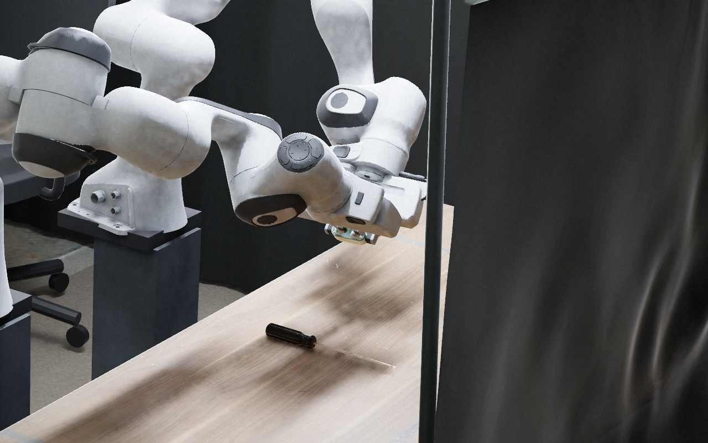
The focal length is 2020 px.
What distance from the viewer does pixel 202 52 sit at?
3488 millimetres

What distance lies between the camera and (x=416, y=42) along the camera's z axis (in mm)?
5173

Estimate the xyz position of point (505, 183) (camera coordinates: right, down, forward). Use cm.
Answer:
(17.6, -4.4, 235.0)

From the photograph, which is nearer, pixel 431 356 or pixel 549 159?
pixel 431 356

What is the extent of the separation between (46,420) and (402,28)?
2.417 metres

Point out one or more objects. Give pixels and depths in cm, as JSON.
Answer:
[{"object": "black screwdriver", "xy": [306, 339], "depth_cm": 325.2}]

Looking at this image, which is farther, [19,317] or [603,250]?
[19,317]

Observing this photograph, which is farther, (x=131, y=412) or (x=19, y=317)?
(x=19, y=317)

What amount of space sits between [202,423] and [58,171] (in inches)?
17.22

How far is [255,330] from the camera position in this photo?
331.2 centimetres

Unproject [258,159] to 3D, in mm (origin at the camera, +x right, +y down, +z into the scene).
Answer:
(-148, -96, 3121)

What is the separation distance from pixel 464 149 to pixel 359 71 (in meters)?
1.371

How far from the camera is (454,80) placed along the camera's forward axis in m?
5.129

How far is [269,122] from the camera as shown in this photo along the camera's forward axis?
124.56 inches

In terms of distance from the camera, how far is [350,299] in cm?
345.6

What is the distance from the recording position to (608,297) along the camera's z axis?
2747 mm

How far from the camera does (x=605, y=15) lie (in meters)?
2.441

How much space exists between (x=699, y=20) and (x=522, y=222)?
1.535 feet
